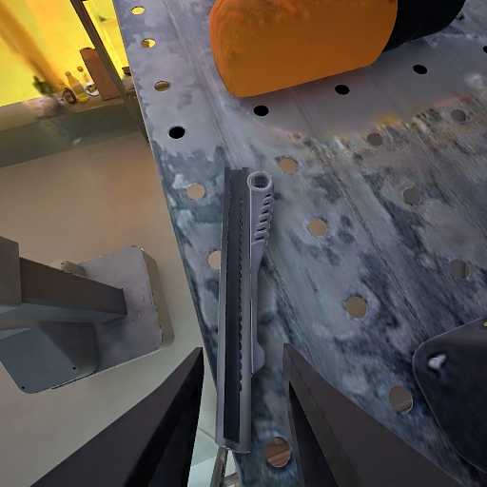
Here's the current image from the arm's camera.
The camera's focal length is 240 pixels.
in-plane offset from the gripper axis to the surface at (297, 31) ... right 3 cm, up 16 cm
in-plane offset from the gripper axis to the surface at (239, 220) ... left 0 cm, up 5 cm
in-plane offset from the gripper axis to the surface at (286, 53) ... right 3 cm, up 15 cm
